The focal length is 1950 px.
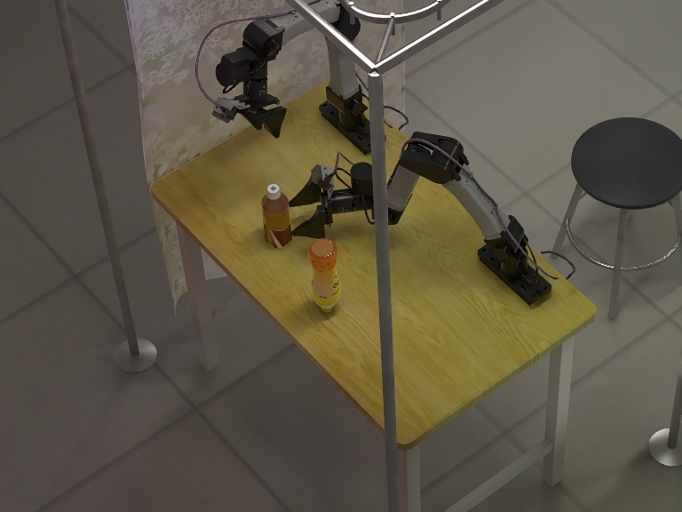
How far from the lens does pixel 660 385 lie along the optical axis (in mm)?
5322

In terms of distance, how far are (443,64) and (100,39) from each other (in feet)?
3.619

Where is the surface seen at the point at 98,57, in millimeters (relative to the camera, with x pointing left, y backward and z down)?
(772, -6207, -631)

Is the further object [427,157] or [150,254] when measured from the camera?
[150,254]

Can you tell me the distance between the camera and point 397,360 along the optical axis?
14.771ft

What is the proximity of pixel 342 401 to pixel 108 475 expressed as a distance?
2.172ft

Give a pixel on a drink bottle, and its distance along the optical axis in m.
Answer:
[325,260], 4.419 m

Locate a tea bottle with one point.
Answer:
(276, 210)

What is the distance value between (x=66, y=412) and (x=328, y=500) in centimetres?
77.9

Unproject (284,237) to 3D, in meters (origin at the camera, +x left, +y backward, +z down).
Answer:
(0.136, -4.702, -0.044)

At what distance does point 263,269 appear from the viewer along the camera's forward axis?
4.688 meters

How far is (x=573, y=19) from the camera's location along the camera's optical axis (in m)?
6.221

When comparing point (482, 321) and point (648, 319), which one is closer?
point (482, 321)

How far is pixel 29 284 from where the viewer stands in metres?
5.641

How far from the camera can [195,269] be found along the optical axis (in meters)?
5.081

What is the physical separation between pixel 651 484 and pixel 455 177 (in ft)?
3.938

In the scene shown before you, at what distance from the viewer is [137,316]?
18.204ft

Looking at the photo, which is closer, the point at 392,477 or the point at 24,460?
the point at 392,477

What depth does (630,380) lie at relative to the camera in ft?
17.505

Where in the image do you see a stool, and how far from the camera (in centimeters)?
[616, 153], 524.4 centimeters
